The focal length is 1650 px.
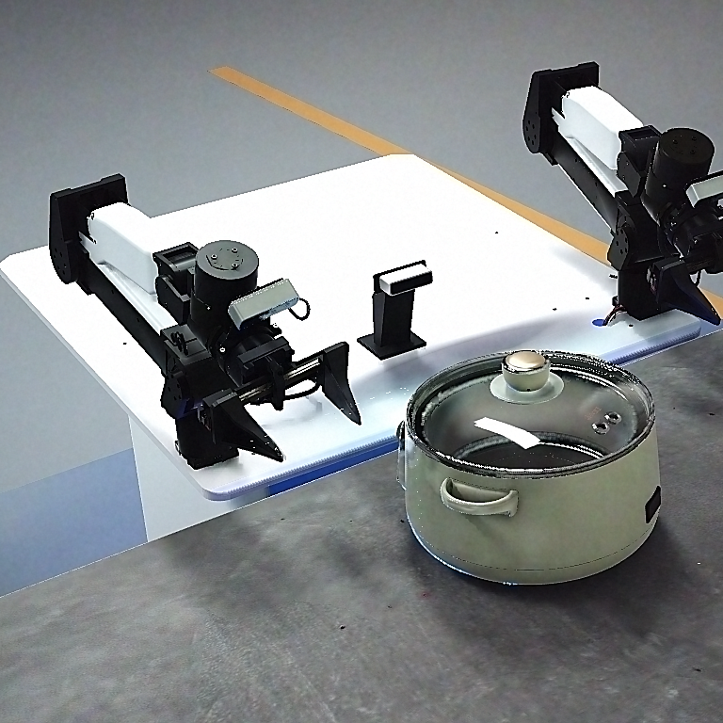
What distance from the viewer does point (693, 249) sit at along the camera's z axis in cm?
185.8

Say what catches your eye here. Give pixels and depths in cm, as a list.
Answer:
- clear glass lid (528,433): 150.7 cm
- green electric pot (526,520): 149.4 cm

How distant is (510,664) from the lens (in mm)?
1454

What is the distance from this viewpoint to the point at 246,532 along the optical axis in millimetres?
1678

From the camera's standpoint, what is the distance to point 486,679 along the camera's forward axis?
1438 mm

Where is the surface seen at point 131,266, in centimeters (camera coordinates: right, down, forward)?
(-24.8, -10.2, 177.7)

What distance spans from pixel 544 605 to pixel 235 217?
1016 mm

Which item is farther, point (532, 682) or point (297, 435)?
point (297, 435)

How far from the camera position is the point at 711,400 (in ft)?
6.06

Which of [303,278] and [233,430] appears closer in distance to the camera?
[233,430]

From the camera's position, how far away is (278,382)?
1.60 m

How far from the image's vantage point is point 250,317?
1.57 m

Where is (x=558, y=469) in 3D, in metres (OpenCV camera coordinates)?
(0.176, 0.096, 1.475)

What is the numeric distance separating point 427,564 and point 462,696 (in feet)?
0.67

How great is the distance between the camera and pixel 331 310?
210.3 cm

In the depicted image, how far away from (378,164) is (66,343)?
66.2 cm

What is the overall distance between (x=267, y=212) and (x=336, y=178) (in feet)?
0.49

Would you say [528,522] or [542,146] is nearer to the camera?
[528,522]
